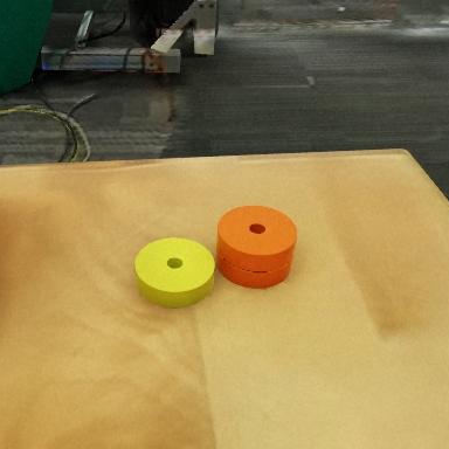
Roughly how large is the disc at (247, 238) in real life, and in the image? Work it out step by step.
Real span ≈ 3.6 cm
Edge pixels: (216, 238), (296, 238)
Span in pixels = 296 − 216 = 80 px
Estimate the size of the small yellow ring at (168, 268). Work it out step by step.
Real span ≈ 3.4 cm
Edge pixels: (135, 272), (213, 272)
Span in pixels = 213 − 135 = 78 px
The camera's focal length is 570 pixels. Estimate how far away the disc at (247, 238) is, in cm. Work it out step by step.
Depth = focal length × real span ÷ span in pixels = 570 × 3.6 ÷ 80 = 25.6 cm
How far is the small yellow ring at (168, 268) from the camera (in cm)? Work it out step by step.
Depth = focal length × real span ÷ span in pixels = 570 × 3.4 ÷ 78 = 24.8 cm
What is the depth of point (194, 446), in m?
0.20
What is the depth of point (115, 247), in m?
0.28
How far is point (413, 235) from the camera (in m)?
0.29
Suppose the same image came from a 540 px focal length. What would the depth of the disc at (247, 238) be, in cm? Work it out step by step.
Depth = focal length × real span ÷ span in pixels = 540 × 3.6 ÷ 80 = 24.3 cm
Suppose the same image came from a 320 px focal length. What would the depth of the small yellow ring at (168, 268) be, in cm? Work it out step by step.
Depth = focal length × real span ÷ span in pixels = 320 × 3.4 ÷ 78 = 13.9 cm
